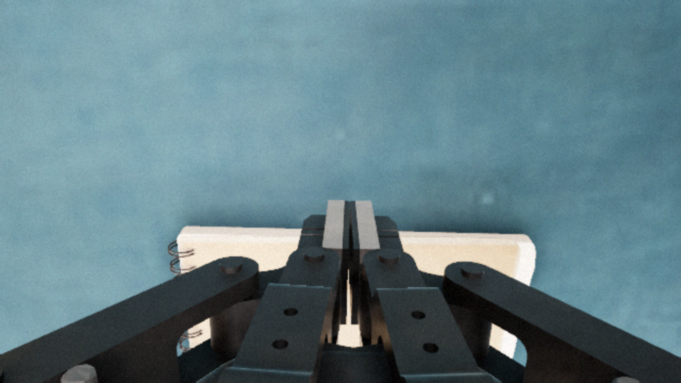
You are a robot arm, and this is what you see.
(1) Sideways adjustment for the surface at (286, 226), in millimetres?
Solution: Left 27 mm
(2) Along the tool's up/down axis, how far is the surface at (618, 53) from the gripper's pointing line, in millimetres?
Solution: Up 51 mm
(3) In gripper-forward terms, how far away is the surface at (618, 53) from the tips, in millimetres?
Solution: 57 mm
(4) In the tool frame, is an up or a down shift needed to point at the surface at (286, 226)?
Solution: Down
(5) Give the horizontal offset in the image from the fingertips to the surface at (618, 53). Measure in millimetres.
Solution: Right 103 mm
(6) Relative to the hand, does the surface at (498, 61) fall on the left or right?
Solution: Right
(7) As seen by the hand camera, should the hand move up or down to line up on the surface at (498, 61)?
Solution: Up
